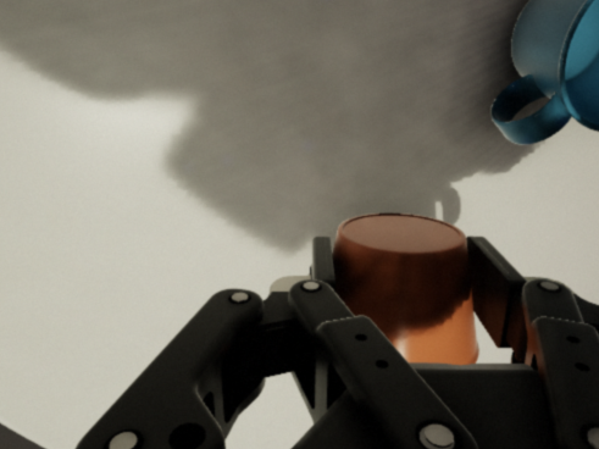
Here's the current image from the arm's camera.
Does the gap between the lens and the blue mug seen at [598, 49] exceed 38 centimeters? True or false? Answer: False
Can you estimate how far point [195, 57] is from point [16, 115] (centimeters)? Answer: 6.9 centimeters
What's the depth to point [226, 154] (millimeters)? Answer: 189 millimeters
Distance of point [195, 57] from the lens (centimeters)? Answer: 16.9 centimeters
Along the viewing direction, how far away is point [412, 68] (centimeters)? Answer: 18.6 centimeters
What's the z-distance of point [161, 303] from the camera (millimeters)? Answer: 219 millimeters
